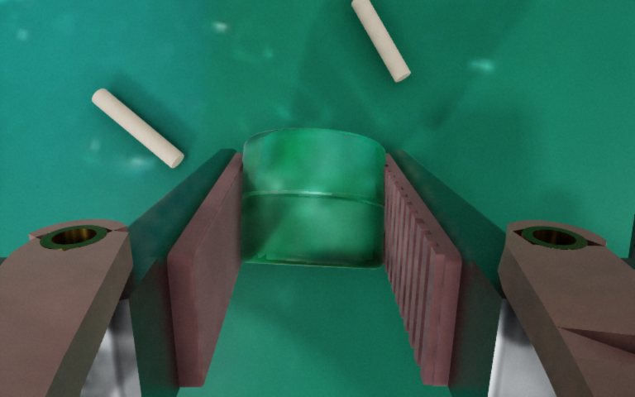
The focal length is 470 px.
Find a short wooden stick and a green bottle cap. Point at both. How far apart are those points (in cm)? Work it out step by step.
Short wooden stick: at (155, 145), depth ≈ 13.1 cm
Green bottle cap: at (301, 193), depth ≈ 8.9 cm
Offset across the image ≈ 4.4 cm
Depth offset = 13.1 - 8.9 = 4.2 cm
Total distance = √(offset across the image² + depth offset²) = √(4.4² + 4.2²) = 6.1 cm
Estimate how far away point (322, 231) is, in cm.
8.7
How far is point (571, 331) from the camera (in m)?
0.03
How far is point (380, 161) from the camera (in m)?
0.10
